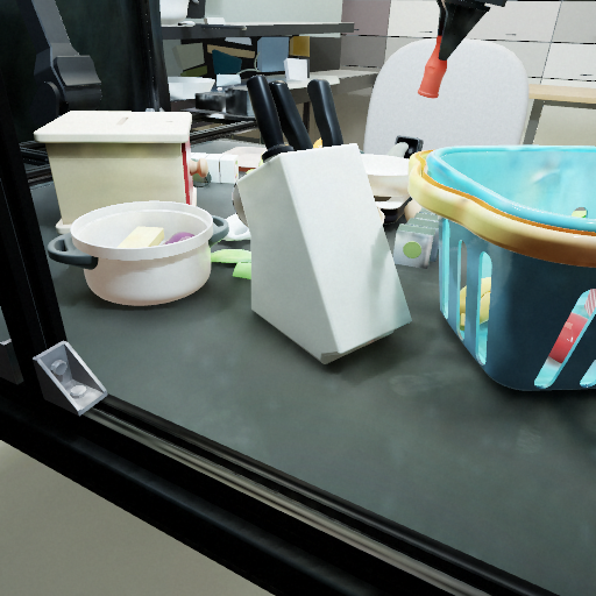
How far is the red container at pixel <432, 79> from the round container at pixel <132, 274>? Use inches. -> approx. 19.8 inches
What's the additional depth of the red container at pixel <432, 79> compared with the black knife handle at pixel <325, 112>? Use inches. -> approx. 11.9 inches
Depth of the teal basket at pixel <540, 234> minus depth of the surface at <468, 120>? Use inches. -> approx. -44.4 inches
